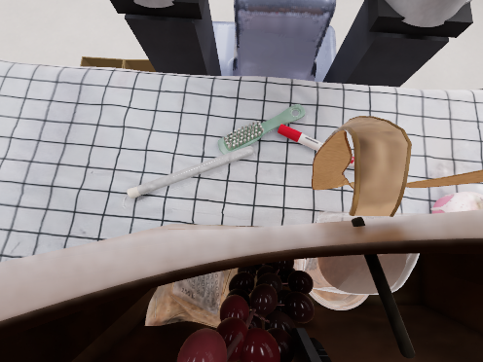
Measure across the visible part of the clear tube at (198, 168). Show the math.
Physical span ≈ 19.4 cm
Edges: (138, 191), (254, 149)
Span in the image = sqrt((254 - 138)^2 + (191 - 149)^2) = 123 px
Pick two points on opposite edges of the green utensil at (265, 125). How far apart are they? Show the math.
Physical span ≈ 16.5 cm
Edges: (219, 148), (303, 108)
Span in the image = sqrt((303 - 219)^2 + (148 - 108)^2) = 93 px
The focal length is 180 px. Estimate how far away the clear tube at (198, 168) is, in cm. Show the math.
Depth = focal length * physical span / span in the image = 180 * 19.4 / 123 = 28.4 cm
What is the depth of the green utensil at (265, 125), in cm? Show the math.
Depth = focal length * physical span / span in the image = 180 * 16.5 / 93 = 31.9 cm
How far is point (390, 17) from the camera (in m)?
0.332
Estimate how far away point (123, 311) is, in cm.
13.4
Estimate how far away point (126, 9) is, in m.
0.357
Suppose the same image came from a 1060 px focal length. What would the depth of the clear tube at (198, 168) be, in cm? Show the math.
Depth = focal length * physical span / span in the image = 1060 * 19.4 / 123 = 167.2 cm
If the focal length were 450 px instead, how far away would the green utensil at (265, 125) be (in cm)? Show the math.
Depth = focal length * physical span / span in the image = 450 * 16.5 / 93 = 79.8 cm
